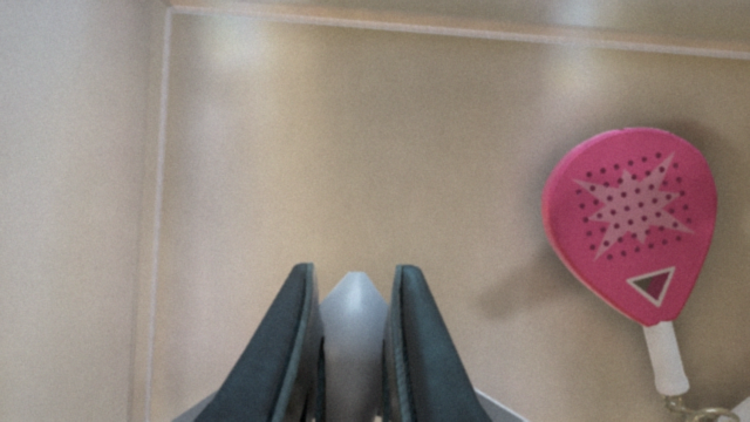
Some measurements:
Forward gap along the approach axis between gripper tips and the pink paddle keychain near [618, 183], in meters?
0.047 meters
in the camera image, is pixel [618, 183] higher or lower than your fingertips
Higher
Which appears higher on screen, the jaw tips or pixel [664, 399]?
The jaw tips
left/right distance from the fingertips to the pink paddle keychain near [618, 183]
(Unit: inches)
Right: 2.6 inches
